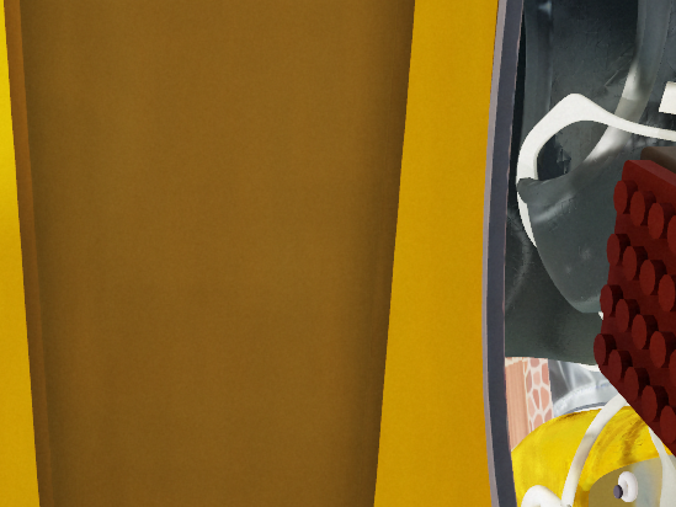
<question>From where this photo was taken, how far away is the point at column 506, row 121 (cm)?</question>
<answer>approximately 9.9 cm</answer>
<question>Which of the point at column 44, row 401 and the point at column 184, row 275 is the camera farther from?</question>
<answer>the point at column 184, row 275</answer>
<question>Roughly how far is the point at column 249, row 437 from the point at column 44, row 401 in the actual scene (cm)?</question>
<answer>approximately 2.5 cm</answer>
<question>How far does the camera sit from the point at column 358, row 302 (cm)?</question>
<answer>approximately 9.2 cm</answer>
